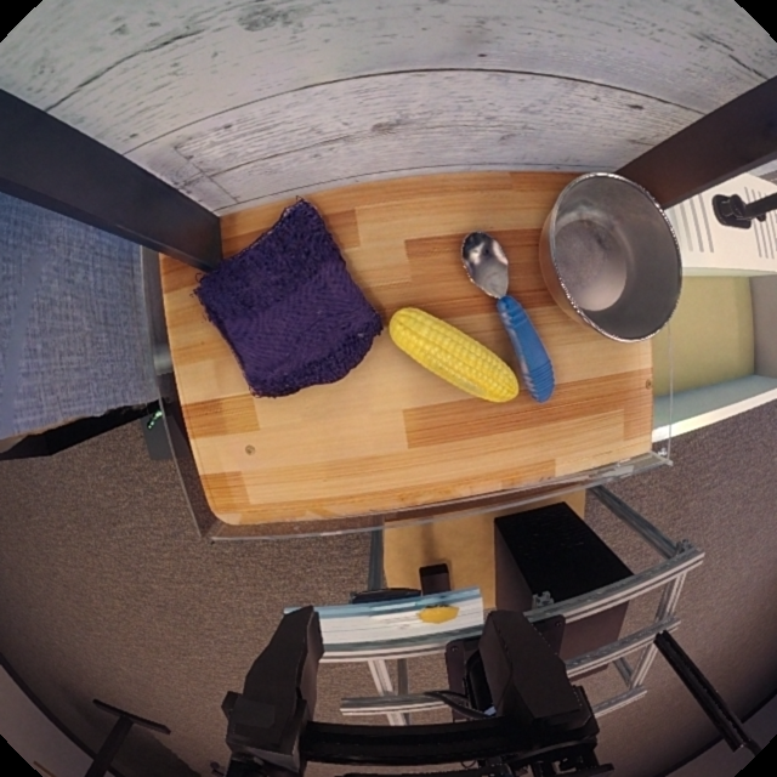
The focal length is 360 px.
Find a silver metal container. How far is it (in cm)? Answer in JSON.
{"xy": [610, 261], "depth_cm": 23.3}
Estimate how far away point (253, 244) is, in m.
0.222
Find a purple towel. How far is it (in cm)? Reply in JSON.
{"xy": [264, 288], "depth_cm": 22.1}
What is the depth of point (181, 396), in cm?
25.0
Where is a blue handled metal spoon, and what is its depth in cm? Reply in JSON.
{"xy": [481, 256], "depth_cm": 23.3}
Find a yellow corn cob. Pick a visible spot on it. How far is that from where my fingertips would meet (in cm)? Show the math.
Where the fingertips would meet: at (407, 639), depth ~ 10.2 cm
Yellow corn cob: at (460, 356), depth ~ 21.4 cm
Forward = object depth - fingertip depth = 21.4 - 10.2 = 11.2 cm
Right of the fingertips ~ 3.7 cm
Down from the fingertips ~ -10.6 cm
Straight-line distance = sqrt(forward**2 + right**2 + down**2) = sqrt(11.2**2 + 3.7**2 + (-10.6)**2) = 15.9 cm
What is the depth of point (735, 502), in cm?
85.1
